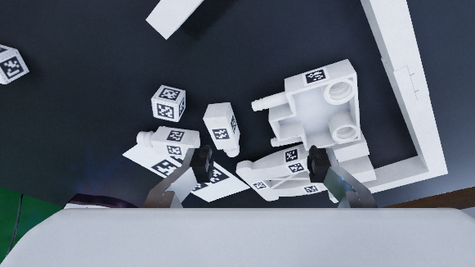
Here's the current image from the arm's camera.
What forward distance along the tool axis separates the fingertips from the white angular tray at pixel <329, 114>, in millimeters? 115 mm
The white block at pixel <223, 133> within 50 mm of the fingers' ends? no
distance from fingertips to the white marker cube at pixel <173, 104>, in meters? 0.144 m
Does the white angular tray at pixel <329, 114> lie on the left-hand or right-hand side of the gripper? right
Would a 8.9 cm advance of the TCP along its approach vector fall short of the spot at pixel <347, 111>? yes
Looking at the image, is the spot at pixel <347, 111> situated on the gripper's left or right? right
